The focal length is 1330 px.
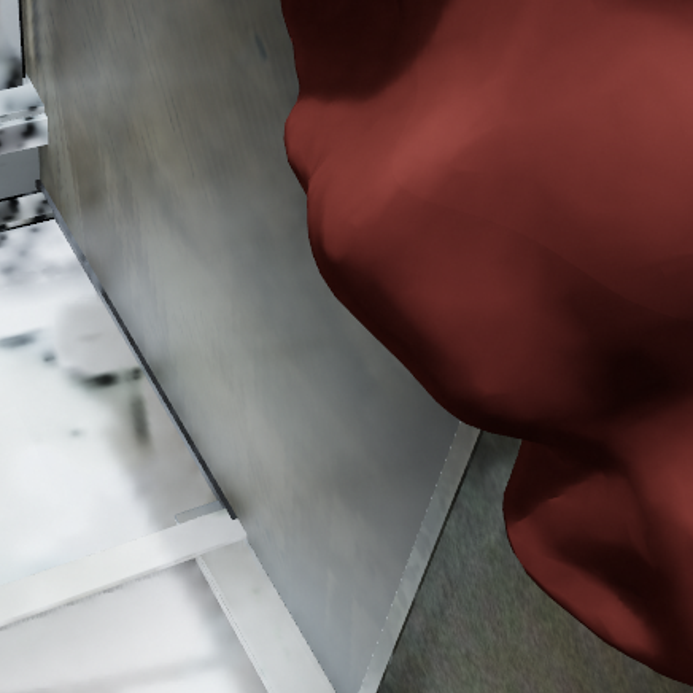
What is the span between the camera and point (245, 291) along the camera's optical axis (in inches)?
69.74

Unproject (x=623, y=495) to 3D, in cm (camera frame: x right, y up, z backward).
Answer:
(3.5, -1.9, -16.6)

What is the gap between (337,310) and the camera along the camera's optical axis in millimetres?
1527

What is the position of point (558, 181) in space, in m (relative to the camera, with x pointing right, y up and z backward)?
(0.020, 0.015, -0.127)

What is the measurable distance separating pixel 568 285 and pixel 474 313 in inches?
0.41

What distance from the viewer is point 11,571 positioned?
197.7 cm

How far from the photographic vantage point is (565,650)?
4.179 ft

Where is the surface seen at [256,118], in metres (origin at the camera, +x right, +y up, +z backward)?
(-0.105, 0.263, -1.583)

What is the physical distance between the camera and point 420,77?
0.444ft

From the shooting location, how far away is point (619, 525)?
169mm

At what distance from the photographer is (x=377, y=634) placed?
1.689 meters

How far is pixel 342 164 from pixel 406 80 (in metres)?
0.012

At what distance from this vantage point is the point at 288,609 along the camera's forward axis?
1980 millimetres

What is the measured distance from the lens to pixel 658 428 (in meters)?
0.155
